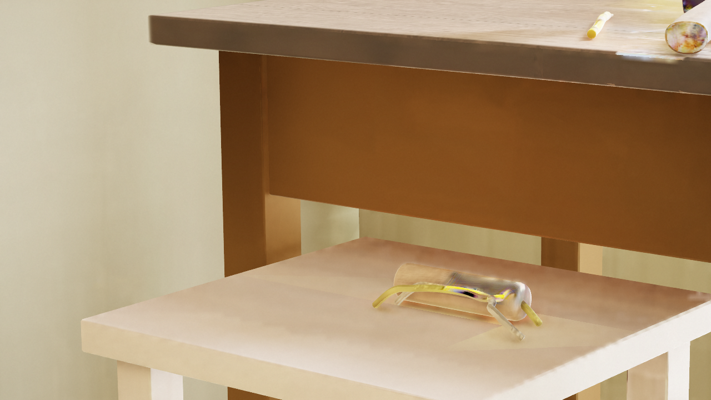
| the pencil at (595, 30) depth (from camera) | 5.1 feet |
| nearer to lens (the surface at (177, 159) / the surface at (560, 144)) | the surface at (560, 144) |
| 3D distance between the pencil at (595, 30) and the surface at (202, 305) | 1.3 feet |
| depth to the surface at (260, 26) | 5.6 feet |
